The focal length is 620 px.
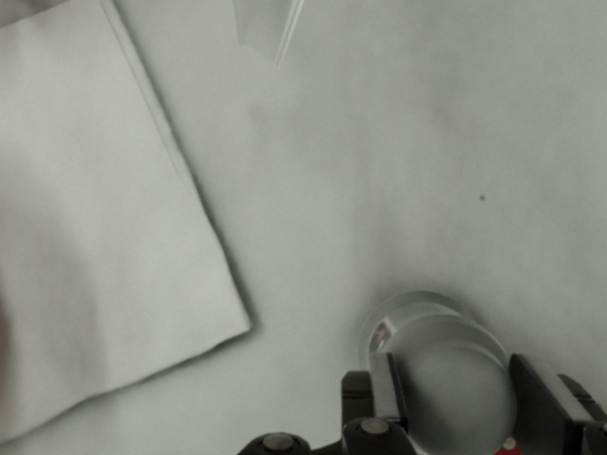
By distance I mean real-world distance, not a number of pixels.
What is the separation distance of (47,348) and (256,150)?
10.8 centimetres

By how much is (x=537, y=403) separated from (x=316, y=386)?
4.30 inches

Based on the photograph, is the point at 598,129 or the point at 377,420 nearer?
the point at 377,420

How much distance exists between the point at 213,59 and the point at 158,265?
81 mm

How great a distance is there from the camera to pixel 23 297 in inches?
9.38

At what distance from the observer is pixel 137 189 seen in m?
0.236

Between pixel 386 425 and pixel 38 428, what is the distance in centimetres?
17.5

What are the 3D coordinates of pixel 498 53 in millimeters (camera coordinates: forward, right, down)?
(235, 74, -66)

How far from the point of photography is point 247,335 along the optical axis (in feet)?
0.785

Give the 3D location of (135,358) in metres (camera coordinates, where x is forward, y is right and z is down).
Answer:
(0.235, -0.062, 0.049)

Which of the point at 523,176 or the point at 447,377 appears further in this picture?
the point at 523,176

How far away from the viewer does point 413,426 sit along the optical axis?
0.496 ft

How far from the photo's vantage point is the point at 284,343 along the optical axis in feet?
0.783

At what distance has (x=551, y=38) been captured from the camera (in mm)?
234

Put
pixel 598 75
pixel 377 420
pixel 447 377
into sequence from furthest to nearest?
1. pixel 598 75
2. pixel 447 377
3. pixel 377 420

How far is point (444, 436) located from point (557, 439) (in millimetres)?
28

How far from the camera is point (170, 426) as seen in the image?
241 mm

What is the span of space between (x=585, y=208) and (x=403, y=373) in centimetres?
11.9

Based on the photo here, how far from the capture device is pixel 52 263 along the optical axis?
238 mm

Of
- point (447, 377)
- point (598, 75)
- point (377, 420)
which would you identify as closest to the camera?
point (377, 420)

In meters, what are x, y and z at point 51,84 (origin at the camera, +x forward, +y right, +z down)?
(0.238, -0.096, -0.054)

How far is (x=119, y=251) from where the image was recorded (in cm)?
23.6

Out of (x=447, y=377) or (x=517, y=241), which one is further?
(x=517, y=241)
